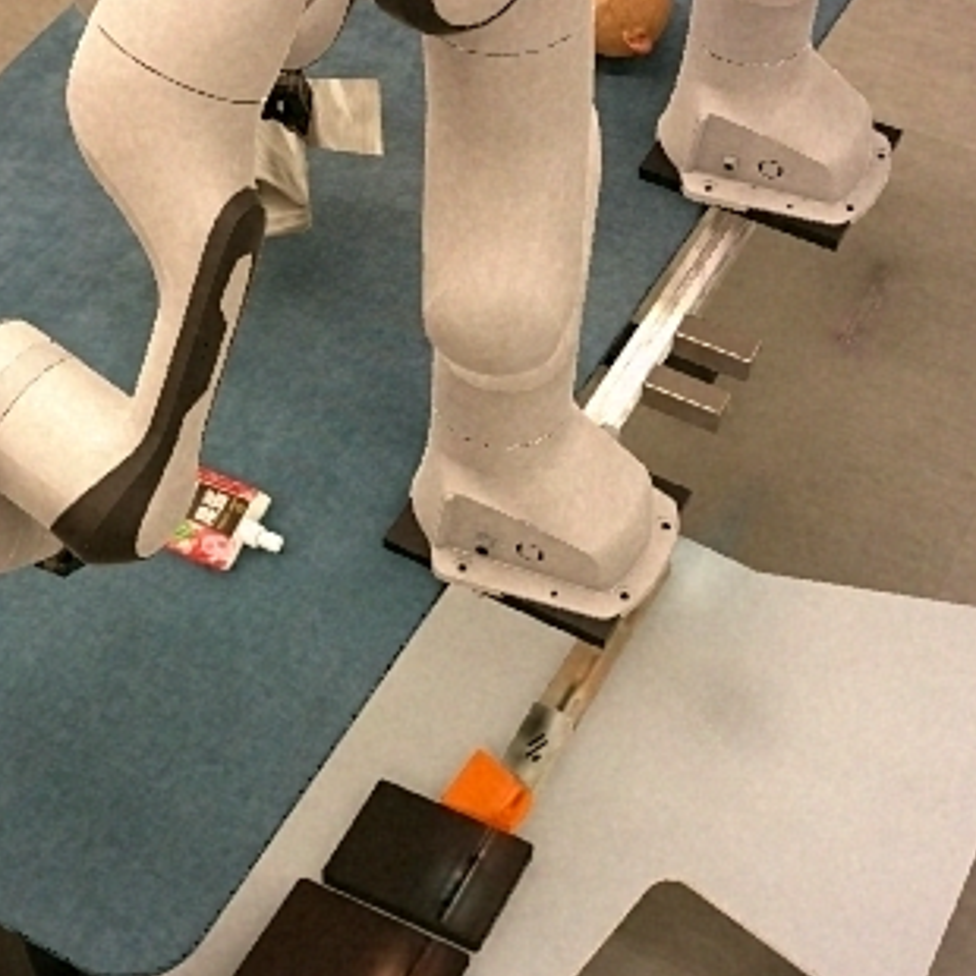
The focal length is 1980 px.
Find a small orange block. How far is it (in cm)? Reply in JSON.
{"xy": [483, 791], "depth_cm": 209.3}
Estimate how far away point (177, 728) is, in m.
1.54
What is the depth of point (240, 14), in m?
1.08
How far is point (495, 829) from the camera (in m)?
2.07
